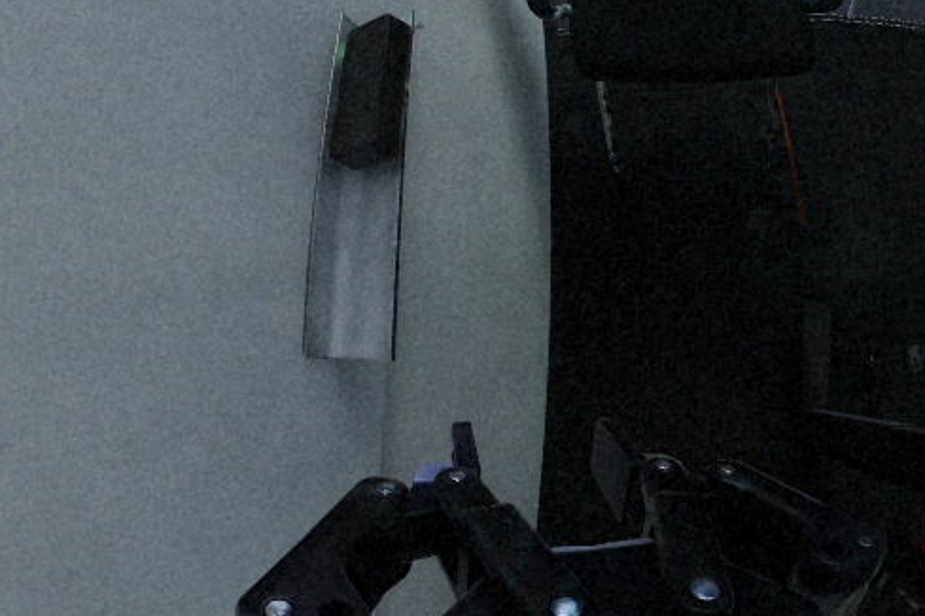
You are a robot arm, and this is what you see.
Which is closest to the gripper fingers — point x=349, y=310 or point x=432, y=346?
Point x=349, y=310
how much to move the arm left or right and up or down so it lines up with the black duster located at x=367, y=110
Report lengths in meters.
Left: 0.087 m, up: 0.164 m
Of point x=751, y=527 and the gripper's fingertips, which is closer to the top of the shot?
The gripper's fingertips
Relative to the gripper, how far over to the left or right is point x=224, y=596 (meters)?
Left: 0.171 m
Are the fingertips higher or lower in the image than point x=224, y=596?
Higher
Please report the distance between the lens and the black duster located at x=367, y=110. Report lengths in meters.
Approximately 0.325 m
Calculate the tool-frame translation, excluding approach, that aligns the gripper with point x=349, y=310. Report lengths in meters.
Left: 0.103 m, up: 0.016 m
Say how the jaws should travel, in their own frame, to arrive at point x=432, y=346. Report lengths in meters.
Left: 0.044 m, down: 0.058 m, forward: 0.384 m
